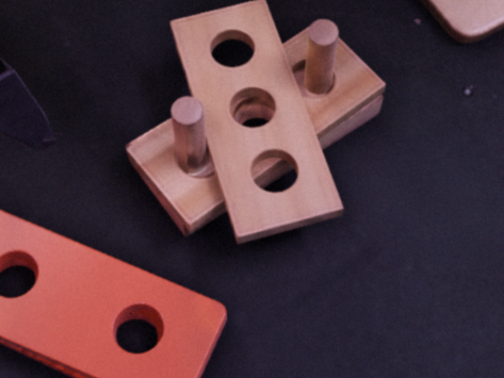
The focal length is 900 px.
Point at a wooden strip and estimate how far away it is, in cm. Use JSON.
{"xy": [199, 198], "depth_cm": 23.7}
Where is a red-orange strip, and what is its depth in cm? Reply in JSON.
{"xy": [65, 318], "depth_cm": 22.5}
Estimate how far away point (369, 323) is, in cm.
23.7
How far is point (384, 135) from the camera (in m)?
0.26
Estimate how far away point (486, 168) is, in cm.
25.9
